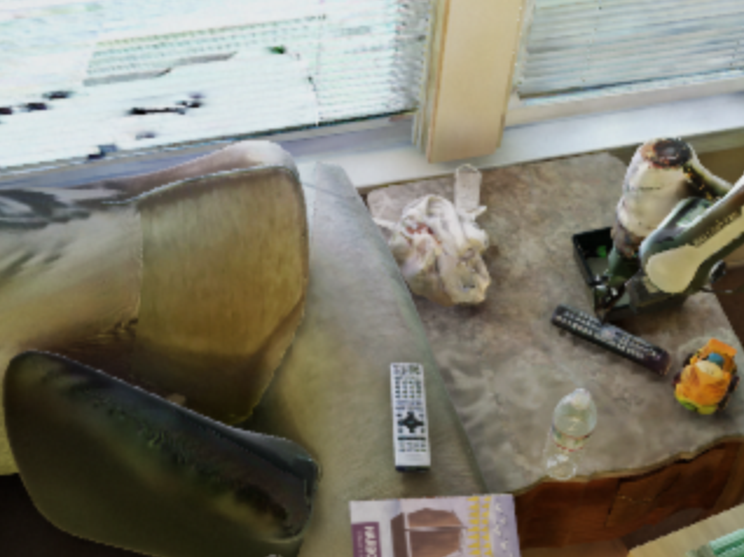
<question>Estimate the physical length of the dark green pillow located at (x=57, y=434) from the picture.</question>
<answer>1.4 feet</answer>
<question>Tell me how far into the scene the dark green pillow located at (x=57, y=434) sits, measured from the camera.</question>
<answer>6.8 feet</answer>
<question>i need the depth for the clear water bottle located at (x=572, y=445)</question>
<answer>7.5 feet</answer>
